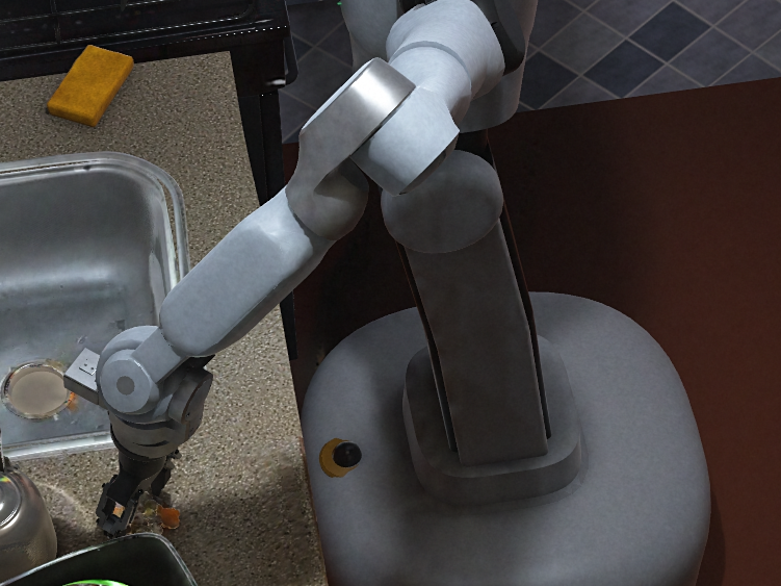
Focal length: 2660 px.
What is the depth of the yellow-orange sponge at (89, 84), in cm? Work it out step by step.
Real size: about 6.6 cm
Edges: (68, 71), (112, 99)
Size in the image = sqrt((112 - 68)^2 + (99 - 71)^2) = 52 px
Distance = focal length * real size / size in the image = 2660 * 6.6 / 52 = 337.6 cm
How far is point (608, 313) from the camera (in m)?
3.85
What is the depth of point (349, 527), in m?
3.62
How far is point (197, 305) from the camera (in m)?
2.50
